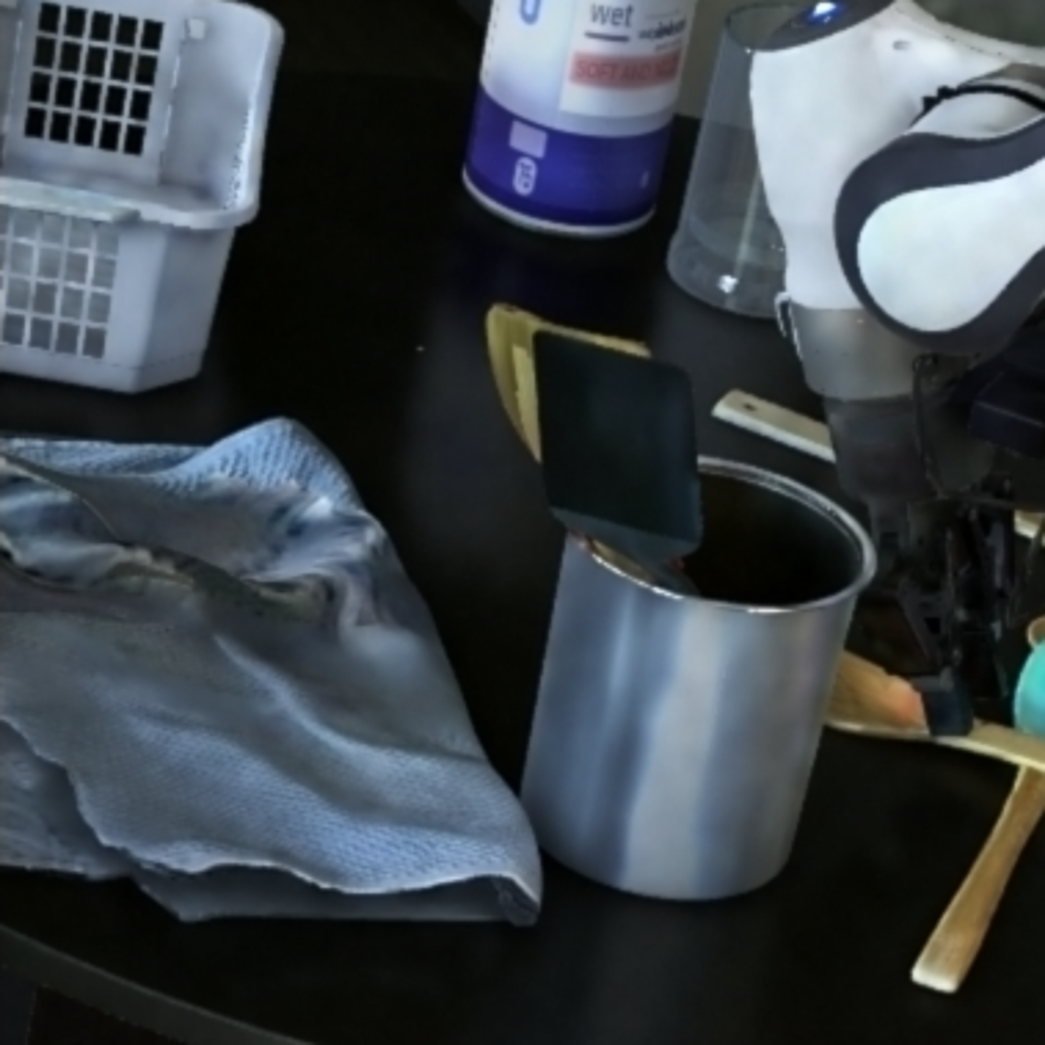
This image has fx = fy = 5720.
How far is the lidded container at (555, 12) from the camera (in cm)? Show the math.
True span ≈ 11.0 cm
Edge pixels: (482, 55), (678, 94)
Span in the image = √((678 - 482)² + (94 - 55)²) = 200 px
Distance = focal length · true span / span in the image = 5720 · 11.0 / 200 = 314.6 cm
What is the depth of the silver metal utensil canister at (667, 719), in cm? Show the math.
True span ≈ 20.6 cm
Edge pixels: (617, 887), (745, 466)
Span in the image = √((745 - 617)² + (887 - 466)²) = 440 px
Distance = focal length · true span / span in the image = 5720 · 20.6 / 440 = 267.8 cm
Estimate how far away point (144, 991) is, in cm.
244.2
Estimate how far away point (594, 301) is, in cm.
311.6
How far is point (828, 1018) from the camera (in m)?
2.532
